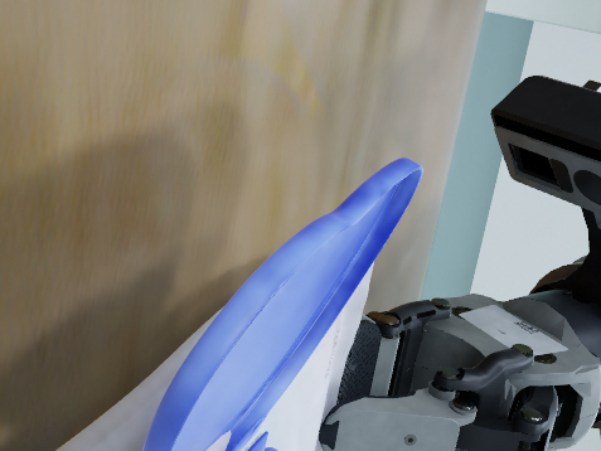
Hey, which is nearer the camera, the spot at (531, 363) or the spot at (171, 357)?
the spot at (171, 357)
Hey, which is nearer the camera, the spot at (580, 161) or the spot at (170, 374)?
the spot at (170, 374)
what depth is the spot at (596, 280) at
40.7 centimetres
